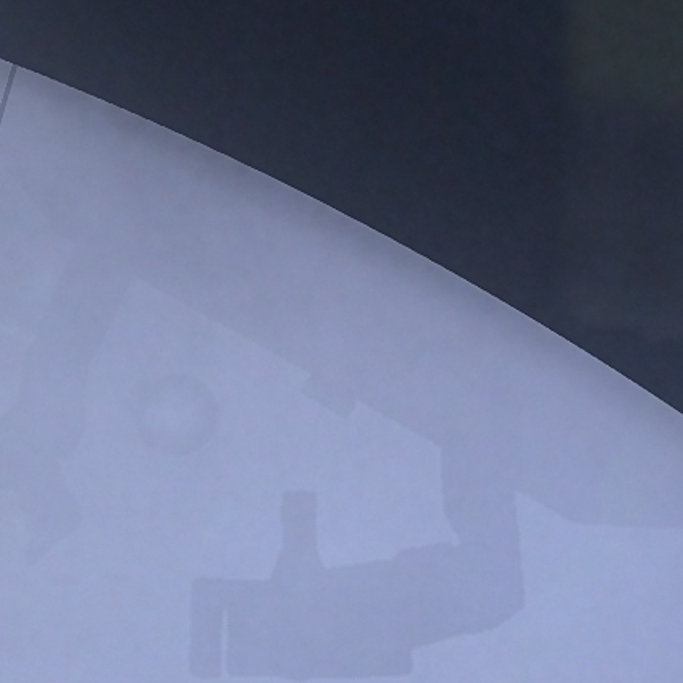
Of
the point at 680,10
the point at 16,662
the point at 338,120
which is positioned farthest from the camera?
the point at 16,662

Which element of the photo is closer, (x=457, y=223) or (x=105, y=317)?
(x=457, y=223)

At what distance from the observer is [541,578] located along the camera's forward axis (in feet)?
0.741

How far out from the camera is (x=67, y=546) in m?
0.216

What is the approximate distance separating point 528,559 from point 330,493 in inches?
3.16

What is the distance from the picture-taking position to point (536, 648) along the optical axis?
219mm

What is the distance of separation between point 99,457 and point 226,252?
0.305 ft

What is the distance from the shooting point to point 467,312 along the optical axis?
249mm

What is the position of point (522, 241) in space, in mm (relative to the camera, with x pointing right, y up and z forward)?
(49, 28, 170)

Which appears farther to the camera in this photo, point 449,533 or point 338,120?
point 449,533

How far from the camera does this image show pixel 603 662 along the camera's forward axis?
0.718ft

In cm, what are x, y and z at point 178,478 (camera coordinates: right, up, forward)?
(-5.9, -5.0, 22.6)

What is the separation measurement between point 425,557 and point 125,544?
11.1 centimetres

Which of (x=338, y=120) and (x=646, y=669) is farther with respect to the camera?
(x=646, y=669)

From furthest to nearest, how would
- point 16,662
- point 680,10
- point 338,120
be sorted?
point 16,662 > point 338,120 > point 680,10

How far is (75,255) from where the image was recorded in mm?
244

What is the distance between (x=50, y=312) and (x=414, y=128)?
164 mm

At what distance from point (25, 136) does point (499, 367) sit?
8.97 inches

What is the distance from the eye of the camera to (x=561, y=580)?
0.742ft

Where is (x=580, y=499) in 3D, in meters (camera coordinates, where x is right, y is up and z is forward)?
(0.094, -0.060, 0.234)

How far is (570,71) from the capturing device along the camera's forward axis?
10.7 centimetres

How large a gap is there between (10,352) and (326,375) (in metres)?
0.126

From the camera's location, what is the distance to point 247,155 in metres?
0.208
